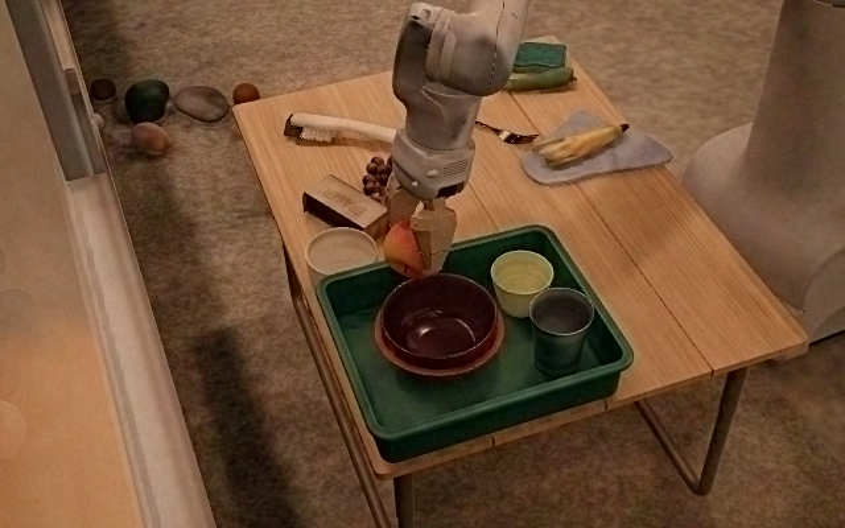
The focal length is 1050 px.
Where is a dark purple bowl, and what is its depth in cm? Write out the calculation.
Position in the image: (460, 328)
Opposite edges: (380, 321), (497, 321)
Apparent size = 497 - 380 = 117 px
Real size ≈ 14.6 cm
Depth = focal length · real size / apparent size = 1050 · 14.6 / 117 = 131.0 cm
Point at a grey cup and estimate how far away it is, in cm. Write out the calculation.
Position in the image: (547, 310)
Opposite edges: (532, 333), (587, 333)
Apparent size = 587 - 532 = 55 px
Real size ≈ 6.7 cm
Depth = focal length · real size / apparent size = 1050 · 6.7 / 55 = 127.9 cm
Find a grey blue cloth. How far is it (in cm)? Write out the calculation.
Position in the image: (629, 148)
Opposite edges: (522, 171), (661, 143)
Apparent size = √((661 - 522)² + (171 - 143)²) = 142 px
Real size ≈ 23.0 cm
Depth = focal length · real size / apparent size = 1050 · 23.0 / 142 = 170.1 cm
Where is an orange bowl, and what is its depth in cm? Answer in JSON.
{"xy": [390, 354], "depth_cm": 129.7}
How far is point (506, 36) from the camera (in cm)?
108.4
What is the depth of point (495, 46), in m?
1.076
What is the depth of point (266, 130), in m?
1.721
